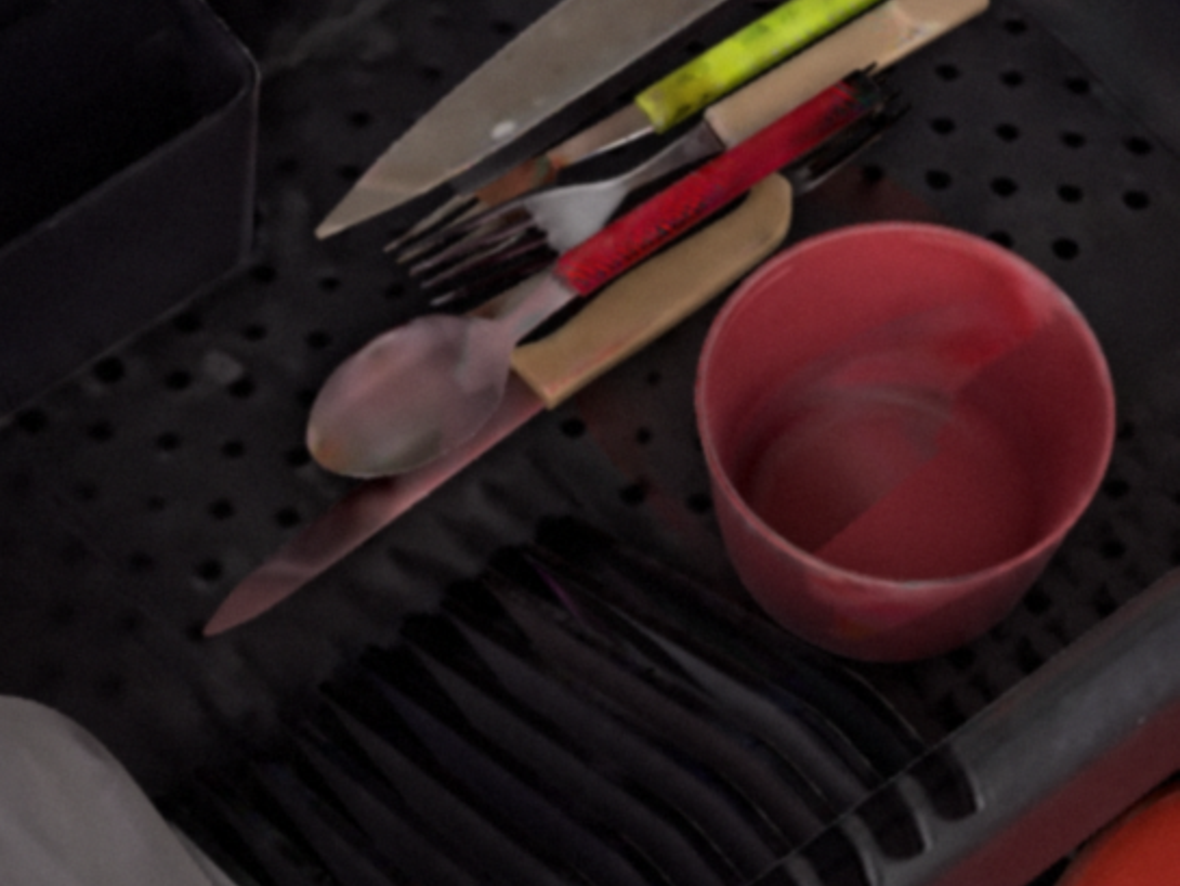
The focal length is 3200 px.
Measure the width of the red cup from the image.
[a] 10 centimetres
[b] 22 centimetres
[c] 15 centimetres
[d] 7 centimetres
[a]
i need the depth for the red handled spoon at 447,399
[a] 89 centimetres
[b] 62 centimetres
[a]
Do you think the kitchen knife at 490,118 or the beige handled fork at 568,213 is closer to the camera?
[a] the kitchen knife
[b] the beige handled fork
[a]
